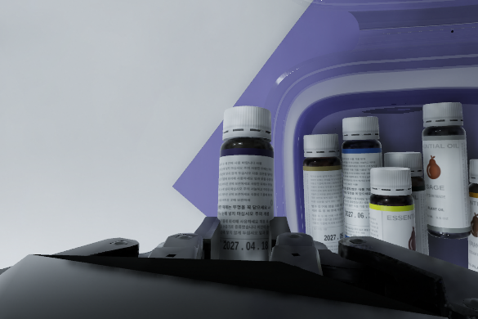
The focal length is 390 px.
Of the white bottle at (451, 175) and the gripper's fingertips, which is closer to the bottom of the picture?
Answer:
the gripper's fingertips
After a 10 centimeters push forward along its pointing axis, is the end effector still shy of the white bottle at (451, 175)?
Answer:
nope
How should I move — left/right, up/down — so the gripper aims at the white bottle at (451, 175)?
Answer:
right by 11.5 centimeters, up by 2.1 centimeters
